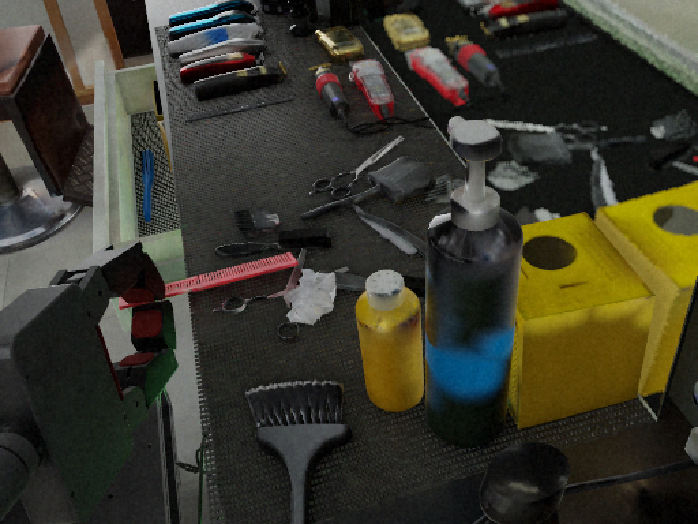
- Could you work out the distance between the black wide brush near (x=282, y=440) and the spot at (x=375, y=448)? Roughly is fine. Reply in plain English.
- About 8 centimeters apart.
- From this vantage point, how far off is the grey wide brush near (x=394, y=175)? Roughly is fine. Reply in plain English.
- The depth is 96 centimeters.
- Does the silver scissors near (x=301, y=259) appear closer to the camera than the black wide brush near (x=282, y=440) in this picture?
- no
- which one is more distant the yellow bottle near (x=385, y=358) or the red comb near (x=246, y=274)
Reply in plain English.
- My answer is the red comb.
